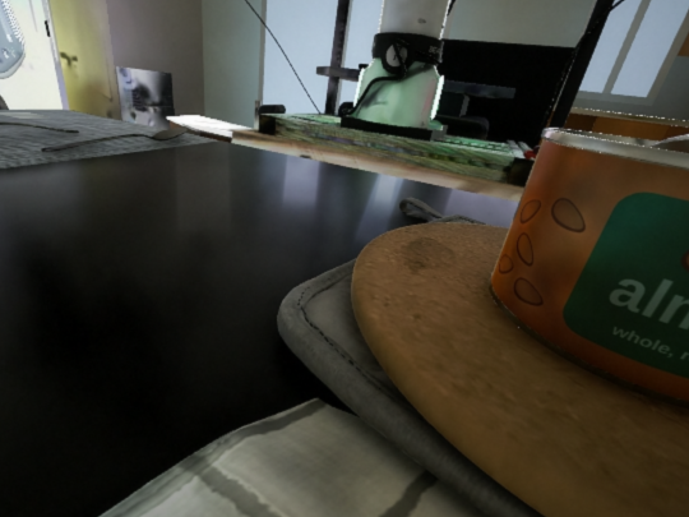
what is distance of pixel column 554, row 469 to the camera 7.6cm
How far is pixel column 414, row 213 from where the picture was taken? 28.3cm
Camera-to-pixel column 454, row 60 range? 95.0cm
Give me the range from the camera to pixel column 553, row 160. 11.2cm
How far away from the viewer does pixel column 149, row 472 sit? 8.0cm
